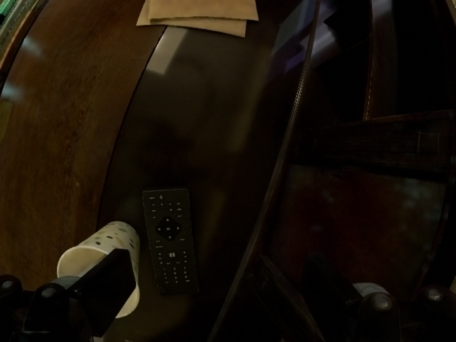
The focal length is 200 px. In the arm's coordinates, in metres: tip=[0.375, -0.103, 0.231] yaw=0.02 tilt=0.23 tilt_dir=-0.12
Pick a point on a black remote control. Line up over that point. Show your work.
Black remote control: pixel (173, 239)
Spot straight below the gripper: (192, 193)
Error right in the image ≈ -0.027 m
Error up in the image ≈ -0.054 m
Image right, in the arm's axes = (cos(yaw), sin(yaw)) = (cos(0.02), sin(0.02)) = (1.000, 0.020)
Image up, in the arm's axes = (-sin(yaw), cos(yaw)) = (-0.020, 1.000)
Move = error right * image right + error up * image up = -0.027 * (1.000, 0.020) + (-0.054) * (-0.020, 1.000) = (-0.026, -0.055) m
Goal = tip + move = (0.375, -0.103) + (-0.026, -0.055) = (0.349, -0.158) m
Distance to move = sqrt((-0.026)^2 + (-0.055)^2) = 0.061 m
Lined up before the move (within 0.02 m)? 0.061 >= 0.02, so no
